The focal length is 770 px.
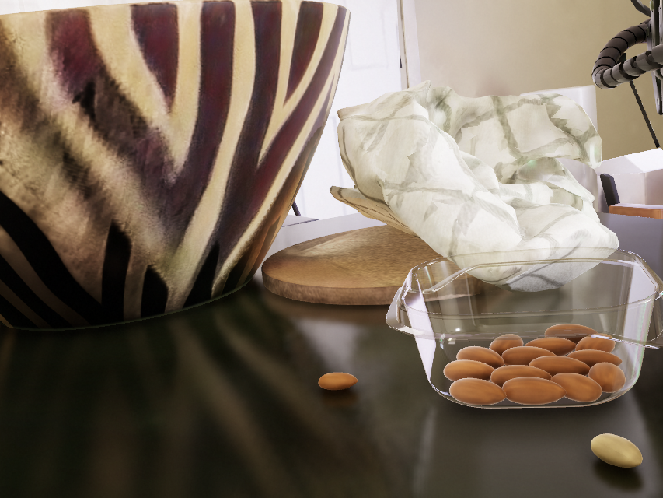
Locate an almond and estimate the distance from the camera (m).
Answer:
(329, 384), 0.277 m

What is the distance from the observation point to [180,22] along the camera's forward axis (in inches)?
12.65

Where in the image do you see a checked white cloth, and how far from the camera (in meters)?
(511, 188), 0.424 meters

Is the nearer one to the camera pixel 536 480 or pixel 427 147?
pixel 536 480

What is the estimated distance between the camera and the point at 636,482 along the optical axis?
0.198 meters

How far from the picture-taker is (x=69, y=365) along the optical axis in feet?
1.135

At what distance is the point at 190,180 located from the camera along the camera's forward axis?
361 millimetres

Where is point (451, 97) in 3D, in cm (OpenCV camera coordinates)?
(7.2, -9.1, 46.3)

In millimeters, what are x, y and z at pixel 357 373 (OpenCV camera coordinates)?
(10, 48, 296)

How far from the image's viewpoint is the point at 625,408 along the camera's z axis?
0.240 m

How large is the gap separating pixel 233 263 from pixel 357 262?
0.237ft

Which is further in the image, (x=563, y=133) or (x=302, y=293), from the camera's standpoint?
(x=563, y=133)

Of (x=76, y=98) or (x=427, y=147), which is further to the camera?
(x=427, y=147)

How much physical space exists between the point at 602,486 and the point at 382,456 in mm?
61

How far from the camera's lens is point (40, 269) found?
1.213ft

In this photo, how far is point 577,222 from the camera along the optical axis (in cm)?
34.5

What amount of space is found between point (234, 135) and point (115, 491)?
0.188 meters

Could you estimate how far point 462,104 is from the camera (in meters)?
0.467

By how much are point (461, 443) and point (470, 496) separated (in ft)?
0.100
